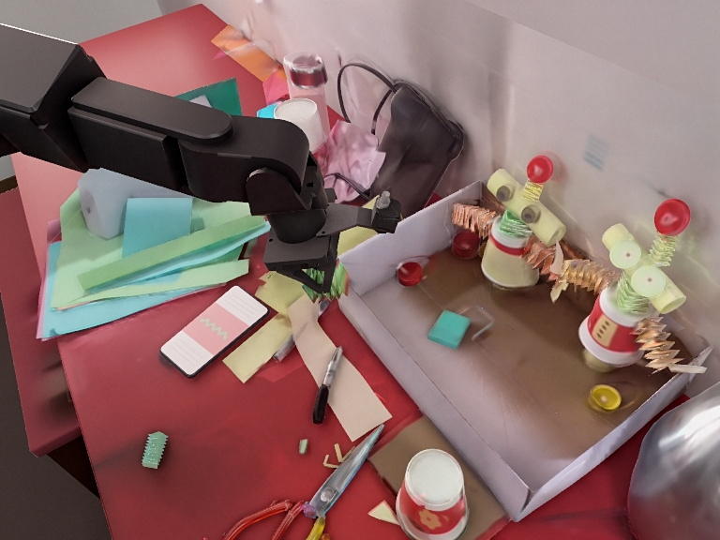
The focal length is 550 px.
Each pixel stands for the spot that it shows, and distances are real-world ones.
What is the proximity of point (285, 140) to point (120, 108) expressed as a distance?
14.8 centimetres

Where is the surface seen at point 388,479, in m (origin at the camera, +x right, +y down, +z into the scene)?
(0.031, 0.227, 0.598)

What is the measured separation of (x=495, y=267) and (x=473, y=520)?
31.6 cm

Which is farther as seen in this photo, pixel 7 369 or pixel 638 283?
pixel 7 369

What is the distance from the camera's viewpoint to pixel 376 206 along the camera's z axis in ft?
1.778

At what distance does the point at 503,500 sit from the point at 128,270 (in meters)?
0.625

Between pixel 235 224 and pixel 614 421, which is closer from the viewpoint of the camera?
pixel 614 421

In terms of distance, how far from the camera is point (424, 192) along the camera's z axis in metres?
0.830

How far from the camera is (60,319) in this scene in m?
0.808

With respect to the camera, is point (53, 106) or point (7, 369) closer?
point (53, 106)

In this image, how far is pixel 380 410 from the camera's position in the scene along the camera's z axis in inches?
25.95

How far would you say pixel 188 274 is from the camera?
33.22 inches

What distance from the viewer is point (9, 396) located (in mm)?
1652

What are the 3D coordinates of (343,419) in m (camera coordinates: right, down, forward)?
(-0.019, 0.178, 0.655)

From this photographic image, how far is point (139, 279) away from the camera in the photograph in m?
0.848

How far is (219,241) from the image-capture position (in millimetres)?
884

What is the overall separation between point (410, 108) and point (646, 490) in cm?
58.1
